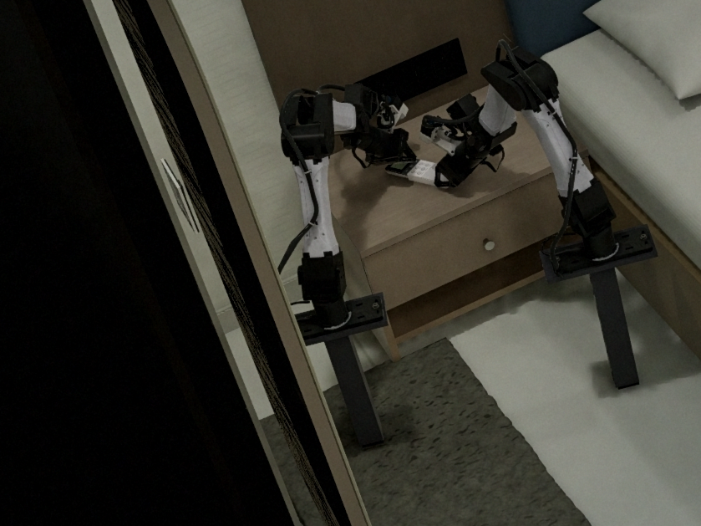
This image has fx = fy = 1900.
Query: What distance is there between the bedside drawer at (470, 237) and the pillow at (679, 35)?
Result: Just about 61 cm.
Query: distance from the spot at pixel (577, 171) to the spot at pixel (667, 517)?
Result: The distance is about 69 cm.
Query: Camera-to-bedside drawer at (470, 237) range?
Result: I'd say 409 cm.
